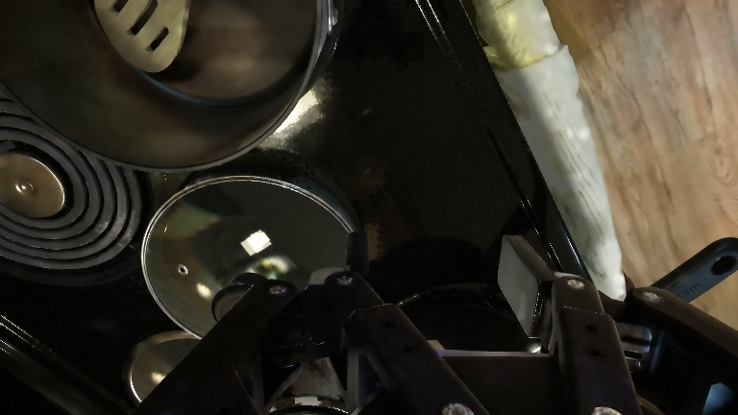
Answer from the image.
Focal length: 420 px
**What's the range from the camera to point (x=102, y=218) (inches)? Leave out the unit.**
15.2

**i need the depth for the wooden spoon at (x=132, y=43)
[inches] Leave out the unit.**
11.8

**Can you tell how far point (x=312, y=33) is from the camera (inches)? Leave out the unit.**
12.2

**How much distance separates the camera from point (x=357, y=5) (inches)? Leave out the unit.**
12.5

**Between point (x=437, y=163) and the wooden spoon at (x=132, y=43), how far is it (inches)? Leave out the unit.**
10.0

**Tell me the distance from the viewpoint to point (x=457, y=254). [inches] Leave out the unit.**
16.8

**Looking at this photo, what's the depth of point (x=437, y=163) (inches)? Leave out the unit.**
15.0

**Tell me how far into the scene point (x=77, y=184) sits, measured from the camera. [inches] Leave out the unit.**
14.6

